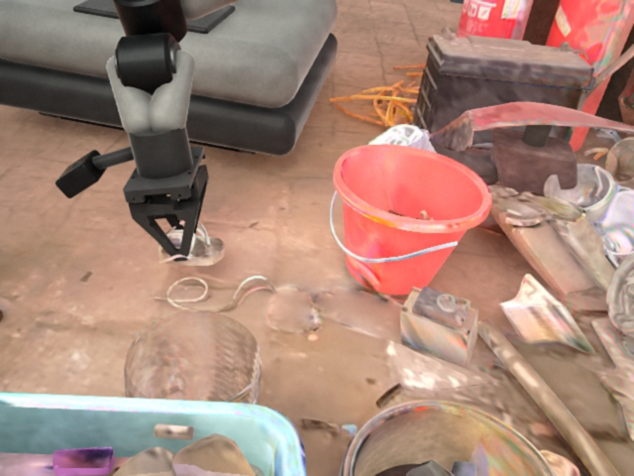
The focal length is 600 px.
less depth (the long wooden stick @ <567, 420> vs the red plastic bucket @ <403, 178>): long wooden stick
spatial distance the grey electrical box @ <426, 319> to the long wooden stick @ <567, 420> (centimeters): 16.1
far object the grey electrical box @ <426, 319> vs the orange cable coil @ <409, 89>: orange cable coil
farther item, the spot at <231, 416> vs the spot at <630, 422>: spot at <630, 422>
